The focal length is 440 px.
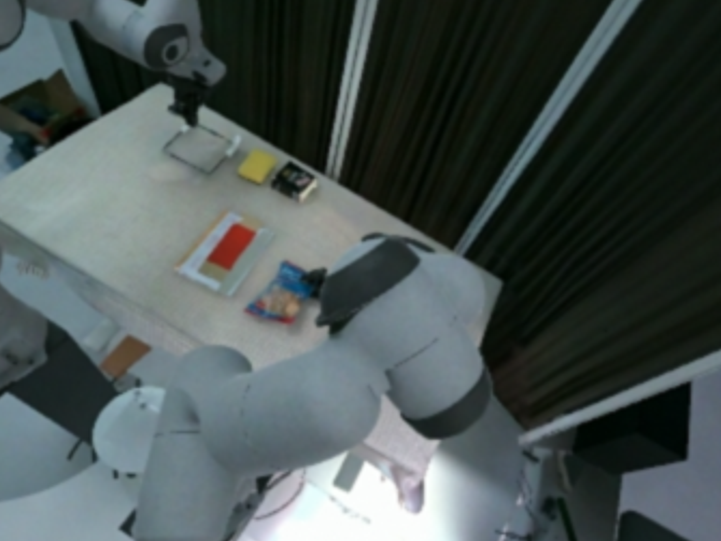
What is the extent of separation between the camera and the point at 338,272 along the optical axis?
1.366 ft

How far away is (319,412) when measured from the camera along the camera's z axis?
1.247 feet

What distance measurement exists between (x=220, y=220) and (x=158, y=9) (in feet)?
1.523

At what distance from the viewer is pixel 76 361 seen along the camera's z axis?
3.479 feet

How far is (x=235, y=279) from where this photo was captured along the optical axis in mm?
1094

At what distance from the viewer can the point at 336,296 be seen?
41.0 centimetres

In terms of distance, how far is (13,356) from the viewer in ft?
2.903

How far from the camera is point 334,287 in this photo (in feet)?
1.356

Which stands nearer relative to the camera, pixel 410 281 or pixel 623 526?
pixel 410 281

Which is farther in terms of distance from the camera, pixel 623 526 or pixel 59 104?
pixel 59 104

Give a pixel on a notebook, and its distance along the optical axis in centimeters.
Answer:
[188,264], 109.5 centimeters

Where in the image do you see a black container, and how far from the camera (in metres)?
[298, 179], 1.245 metres

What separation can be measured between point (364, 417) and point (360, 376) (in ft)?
0.118

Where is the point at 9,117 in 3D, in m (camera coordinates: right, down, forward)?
(-1.246, -0.547, 1.751)

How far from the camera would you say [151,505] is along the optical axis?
1.673 feet

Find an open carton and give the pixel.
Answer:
(39, 136)

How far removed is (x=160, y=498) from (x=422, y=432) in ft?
1.000

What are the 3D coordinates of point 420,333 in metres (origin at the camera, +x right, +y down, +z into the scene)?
(0.057, 0.057, 0.401)

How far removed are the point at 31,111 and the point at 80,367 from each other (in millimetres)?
1209

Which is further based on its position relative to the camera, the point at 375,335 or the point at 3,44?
the point at 3,44
